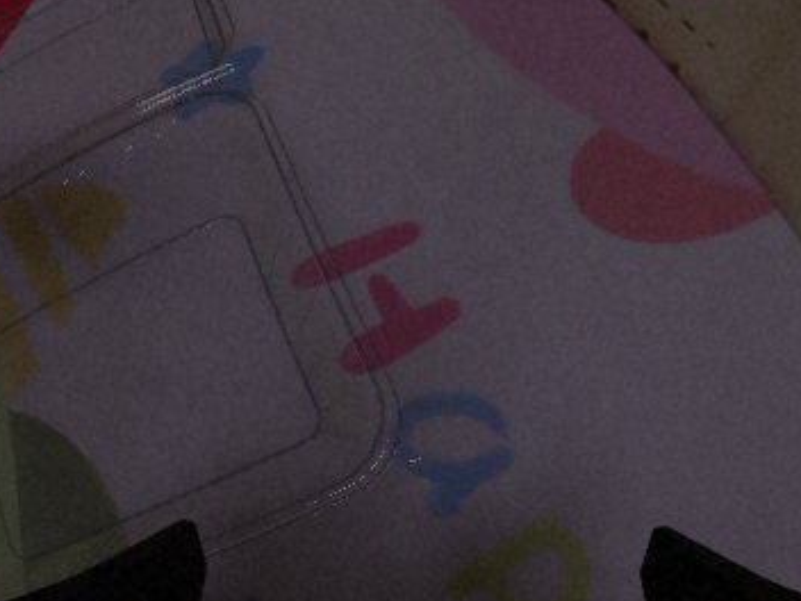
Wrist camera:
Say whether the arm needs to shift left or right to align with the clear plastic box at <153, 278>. Left.
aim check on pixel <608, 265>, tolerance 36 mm No.
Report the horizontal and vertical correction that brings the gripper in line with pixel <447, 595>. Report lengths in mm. Right by 7 mm, down by 85 mm.
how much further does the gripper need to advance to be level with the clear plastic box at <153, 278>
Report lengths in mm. 139 mm.
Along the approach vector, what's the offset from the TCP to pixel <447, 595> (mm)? 65 mm.
